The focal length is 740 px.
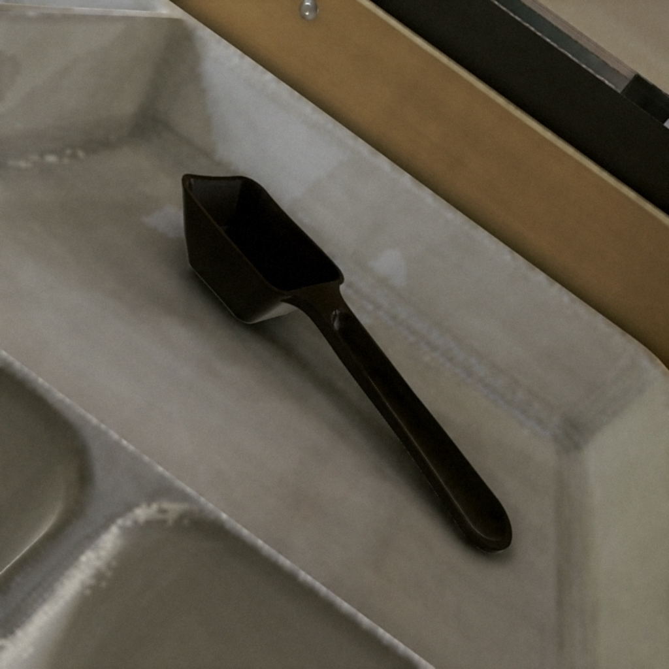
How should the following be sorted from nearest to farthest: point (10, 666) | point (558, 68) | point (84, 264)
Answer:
point (10, 666) < point (84, 264) < point (558, 68)

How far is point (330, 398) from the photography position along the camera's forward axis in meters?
0.23

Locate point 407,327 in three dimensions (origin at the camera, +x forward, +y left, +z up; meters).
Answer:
(0.298, -0.029, 0.003)

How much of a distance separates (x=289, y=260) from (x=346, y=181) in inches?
2.21

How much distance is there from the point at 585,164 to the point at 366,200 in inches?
3.37

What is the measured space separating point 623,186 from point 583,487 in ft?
0.38

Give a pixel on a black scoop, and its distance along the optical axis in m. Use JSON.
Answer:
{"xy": [248, 262], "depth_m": 0.218}

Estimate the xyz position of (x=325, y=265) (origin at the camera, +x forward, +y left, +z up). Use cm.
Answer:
(25.4, 0.3, 2.4)

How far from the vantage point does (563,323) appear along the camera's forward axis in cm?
29.2

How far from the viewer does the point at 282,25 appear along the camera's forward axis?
0.30 meters

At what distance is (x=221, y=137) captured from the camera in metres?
0.30

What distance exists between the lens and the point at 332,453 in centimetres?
20.7

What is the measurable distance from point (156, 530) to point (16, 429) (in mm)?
24

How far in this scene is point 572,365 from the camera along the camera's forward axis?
295mm

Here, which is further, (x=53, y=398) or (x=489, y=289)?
(x=489, y=289)

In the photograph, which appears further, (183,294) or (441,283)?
(441,283)

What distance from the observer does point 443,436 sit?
0.23 m

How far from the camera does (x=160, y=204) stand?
0.27 metres
